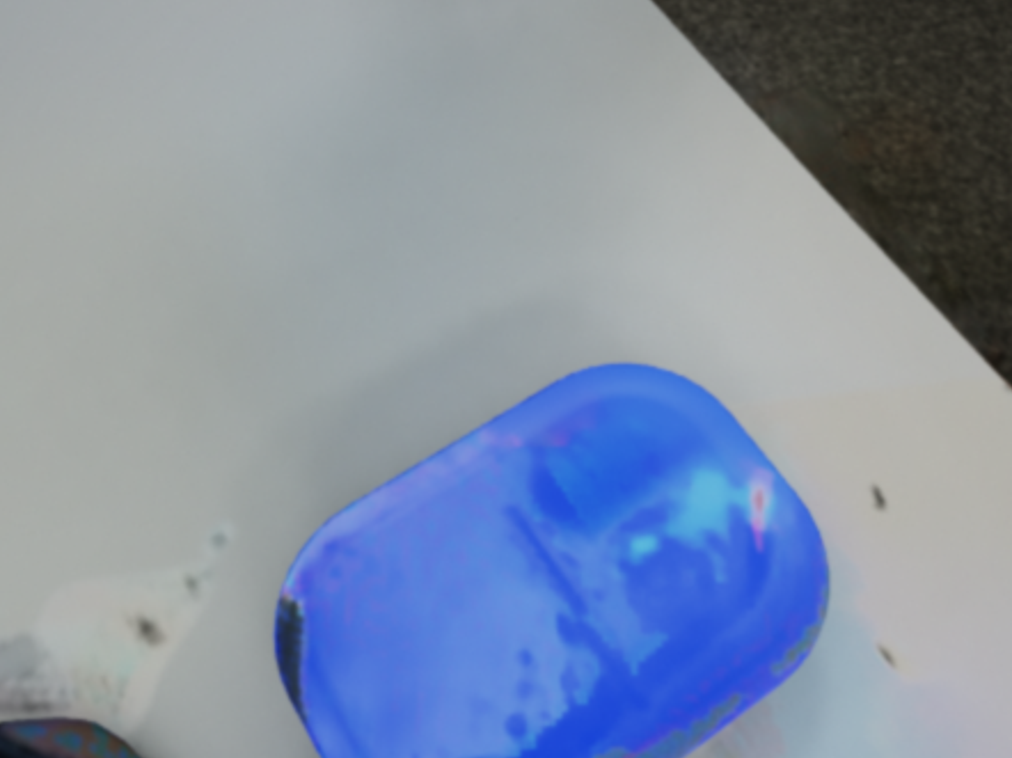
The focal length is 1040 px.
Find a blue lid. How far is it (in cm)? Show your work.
Position in the image: (502, 635)
Edge pixels: (318, 753), (781, 476)
Size in the image = sqrt((781 - 318)**2 + (753 - 476)**2) = 540 px
True size ~ 13.3 cm
Depth = focal length * true size / size in the image = 1040 * 13.3 / 540 = 25.6 cm
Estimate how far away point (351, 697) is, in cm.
24.6
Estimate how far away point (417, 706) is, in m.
0.246
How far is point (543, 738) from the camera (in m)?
0.243
